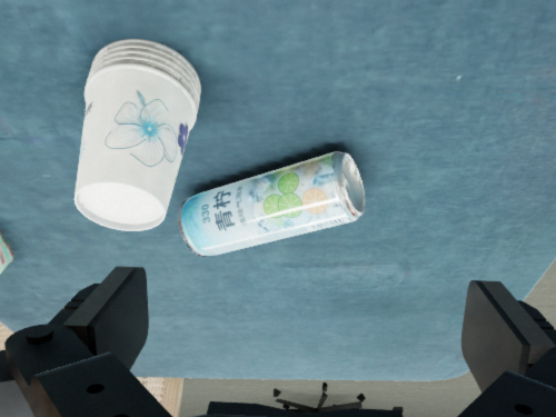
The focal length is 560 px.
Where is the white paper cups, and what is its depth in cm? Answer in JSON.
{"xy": [167, 70], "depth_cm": 34.4}
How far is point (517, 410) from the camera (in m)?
0.080
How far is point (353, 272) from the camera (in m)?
0.618
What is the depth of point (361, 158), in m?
0.443
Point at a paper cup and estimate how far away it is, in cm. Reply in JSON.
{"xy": [111, 56], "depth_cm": 34.3}
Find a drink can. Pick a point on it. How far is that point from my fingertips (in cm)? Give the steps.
Where the fingertips would meet: pixel (304, 297), depth ~ 15.5 cm
Drink can: pixel (298, 198), depth ~ 41.5 cm
Forward = object depth - fingertip depth = 41.5 - 15.5 = 26.0 cm
Right of the fingertips ~ 0.7 cm
Down from the fingertips ~ -4.4 cm
Distance = sqrt(forward**2 + right**2 + down**2) = sqrt(26.0**2 + 0.7**2 + (-4.4)**2) = 26.4 cm
